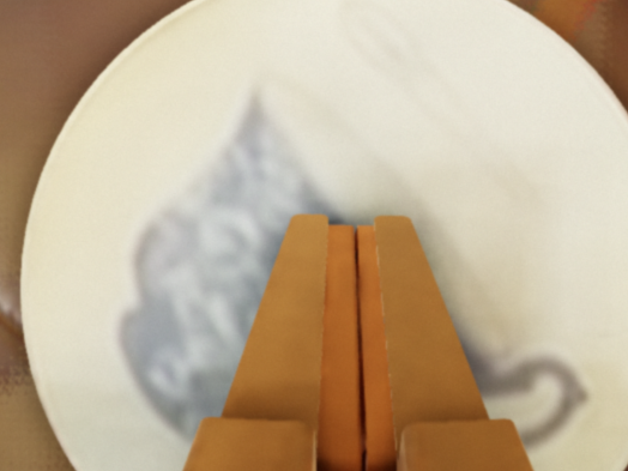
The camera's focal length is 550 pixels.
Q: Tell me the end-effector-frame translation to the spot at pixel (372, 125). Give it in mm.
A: right by 3 mm, up by 13 mm, forward by 16 mm
